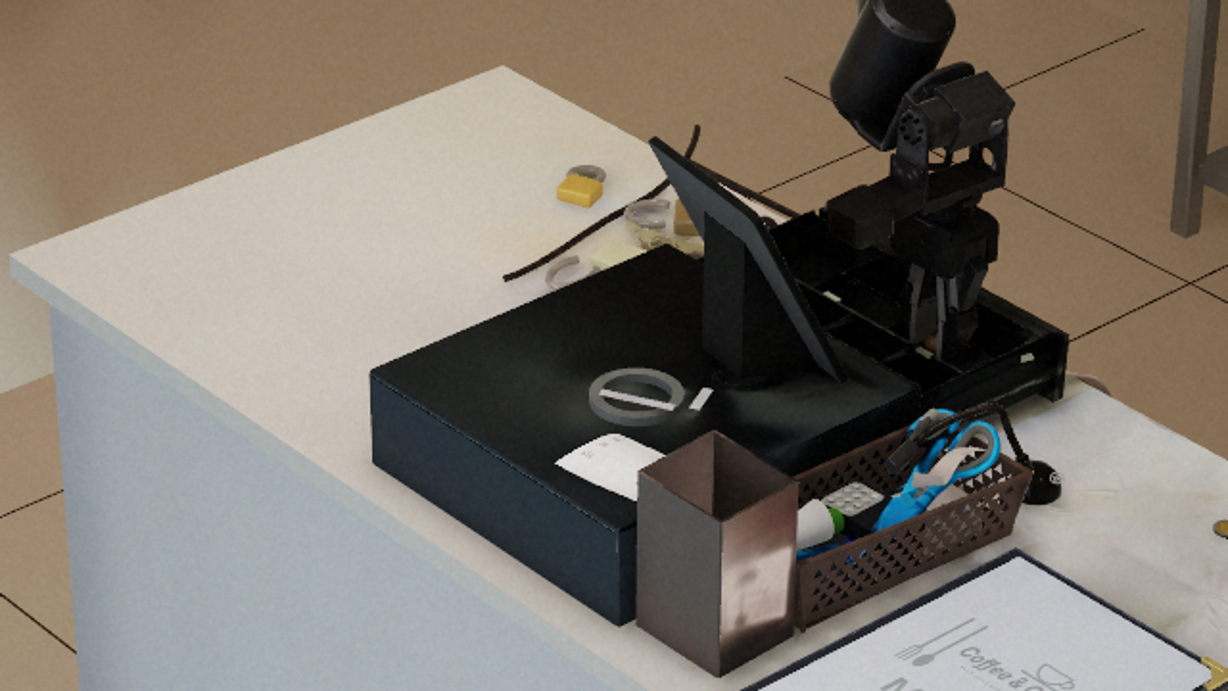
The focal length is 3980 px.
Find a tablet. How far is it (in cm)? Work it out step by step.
Pixel: (747, 283)
Opposite edges: (652, 136), (781, 372)
Size in pixels = √((781 − 652)² + (372 − 136)²) = 269 px
Physical size ≈ 23.2 cm
Depth = focal length × physical size / size in pixels = 3980 × 23.2 / 269 = 343.3 cm
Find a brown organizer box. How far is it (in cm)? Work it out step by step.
Pixel: (735, 559)
Opposite edges: (715, 677), (718, 431)
Size in pixels = √((718 − 715)² + (677 − 431)²) = 246 px
Physical size ≈ 19.8 cm
Depth = focal length × physical size / size in pixels = 3980 × 19.8 / 246 = 320.3 cm
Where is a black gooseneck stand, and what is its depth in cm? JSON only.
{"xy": [1040, 492], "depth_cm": 338.6}
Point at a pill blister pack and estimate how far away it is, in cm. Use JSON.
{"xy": [845, 500], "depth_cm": 330.8}
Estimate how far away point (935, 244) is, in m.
3.401
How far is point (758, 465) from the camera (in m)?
3.181
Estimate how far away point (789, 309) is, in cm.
335.3
